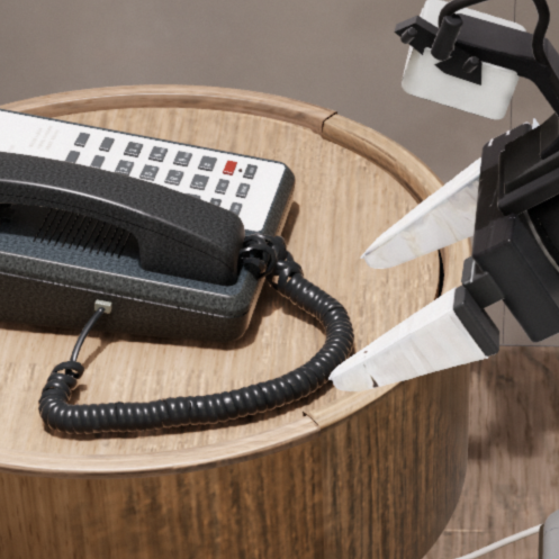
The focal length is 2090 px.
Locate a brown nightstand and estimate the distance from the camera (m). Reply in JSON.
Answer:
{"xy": [414, 463], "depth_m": 1.184}

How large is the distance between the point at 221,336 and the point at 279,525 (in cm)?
11.5

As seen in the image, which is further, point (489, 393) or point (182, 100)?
point (489, 393)

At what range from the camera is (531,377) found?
205.3cm

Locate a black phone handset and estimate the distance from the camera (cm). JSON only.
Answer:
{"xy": [179, 226], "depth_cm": 116.5}

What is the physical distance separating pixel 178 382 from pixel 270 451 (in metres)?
0.085

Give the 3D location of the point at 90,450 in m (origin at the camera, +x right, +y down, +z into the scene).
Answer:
(-0.100, 0.091, 1.110)

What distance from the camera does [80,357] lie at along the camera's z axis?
3.864ft

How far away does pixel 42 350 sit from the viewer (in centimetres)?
118.4

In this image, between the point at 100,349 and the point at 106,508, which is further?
the point at 100,349

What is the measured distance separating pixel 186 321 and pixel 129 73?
0.812 m

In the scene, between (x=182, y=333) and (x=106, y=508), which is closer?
(x=106, y=508)

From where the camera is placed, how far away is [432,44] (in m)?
0.789

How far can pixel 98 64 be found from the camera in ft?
6.386

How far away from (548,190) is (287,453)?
1.106 feet

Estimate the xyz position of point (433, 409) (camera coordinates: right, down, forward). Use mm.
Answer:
(87, 74, 1184)

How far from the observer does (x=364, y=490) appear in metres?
1.156

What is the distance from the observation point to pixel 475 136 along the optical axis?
1959 mm

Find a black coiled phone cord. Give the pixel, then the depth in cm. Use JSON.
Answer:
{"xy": [126, 421], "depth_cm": 111.1}

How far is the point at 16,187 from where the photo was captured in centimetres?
117.2
